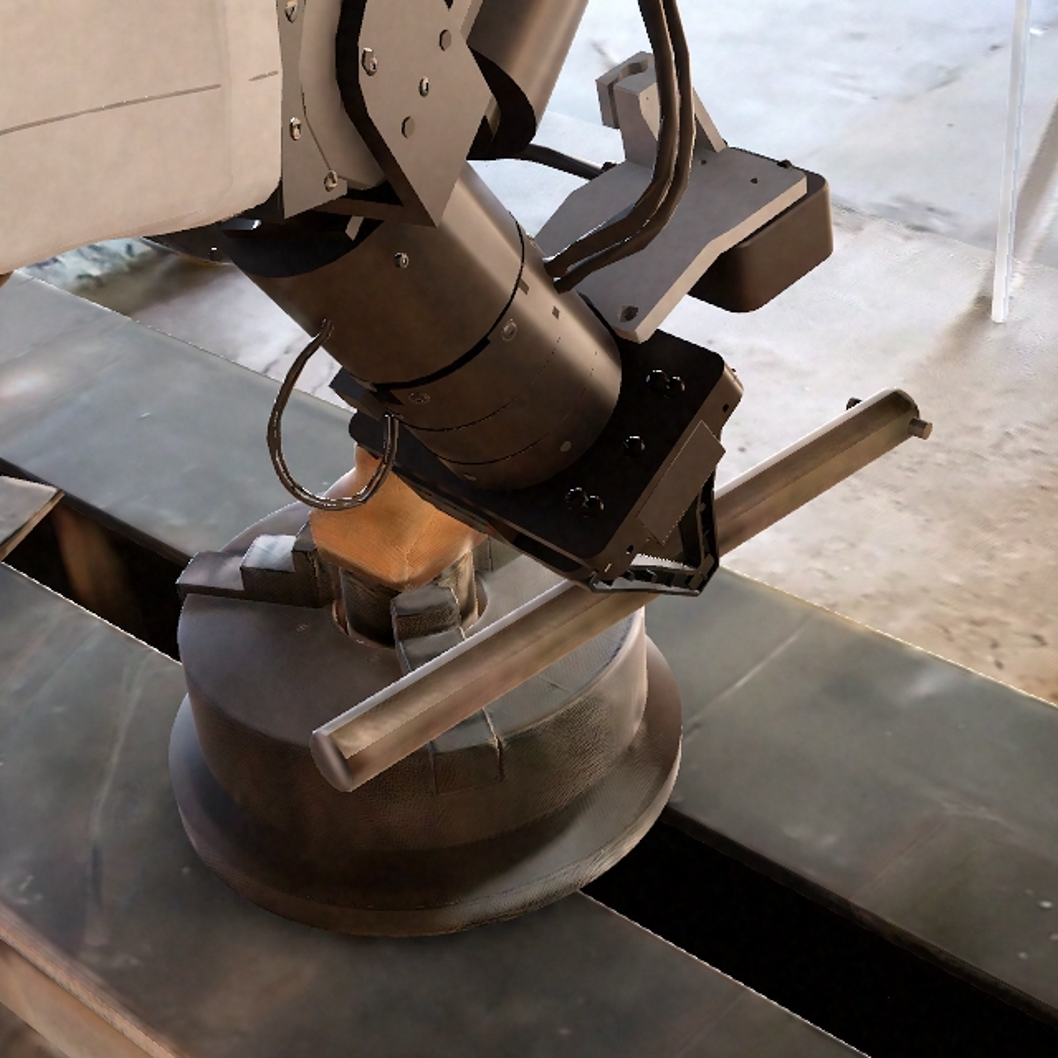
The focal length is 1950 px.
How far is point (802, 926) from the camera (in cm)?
85.0
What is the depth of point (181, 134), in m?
0.343
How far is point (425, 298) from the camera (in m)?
0.451
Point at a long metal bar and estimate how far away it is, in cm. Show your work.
Pixel: (544, 622)
Edges: (464, 640), (500, 697)
Size in the image = √((500 − 464)² + (697 − 640)²) = 67 px
Real size ≈ 1.9 cm
Depth = focal length × real size ÷ size in the image = 1950 × 1.9 ÷ 67 = 55.3 cm
